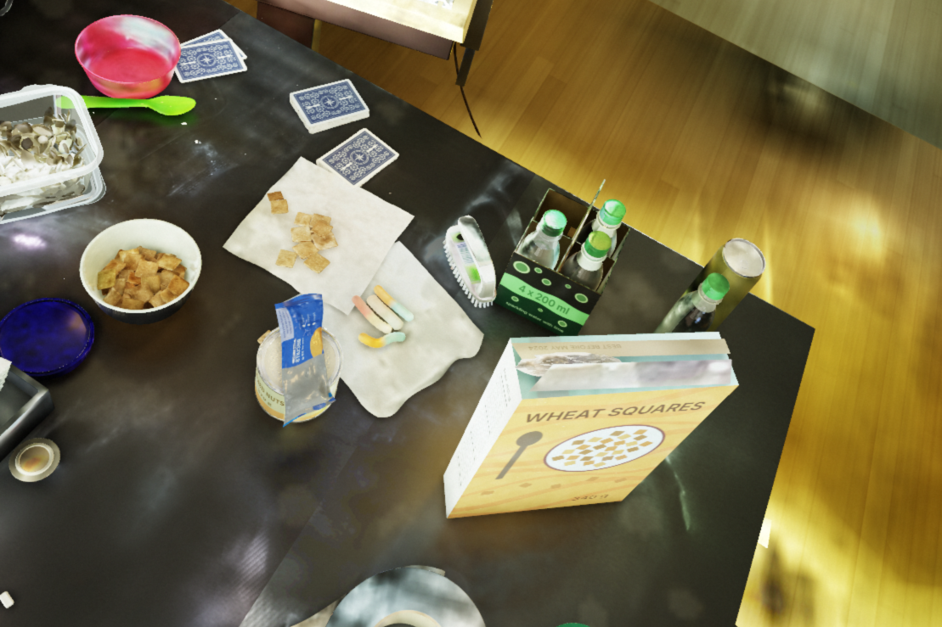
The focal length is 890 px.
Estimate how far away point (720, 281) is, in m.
0.991
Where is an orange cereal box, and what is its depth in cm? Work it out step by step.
Pixel: (521, 433)
Edge pixels: (465, 429), (720, 403)
Size in pixels = sqrt((720 - 465)^2 + (429 - 403)^2) = 256 px
Physical size ≈ 23.4 cm
Distance = focal length * physical size / size in pixels = 890 * 23.4 / 256 = 81.4 cm
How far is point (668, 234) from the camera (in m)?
2.239
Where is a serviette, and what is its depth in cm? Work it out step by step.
Pixel: (361, 236)
Edge pixels: (262, 199), (378, 266)
Size in pixels = sqrt((378 - 262)^2 + (266 - 199)^2) = 134 px
Physical size ≈ 16.4 cm
Distance = focal length * physical size / size in pixels = 890 * 16.4 / 134 = 108.9 cm
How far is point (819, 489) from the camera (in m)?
1.912
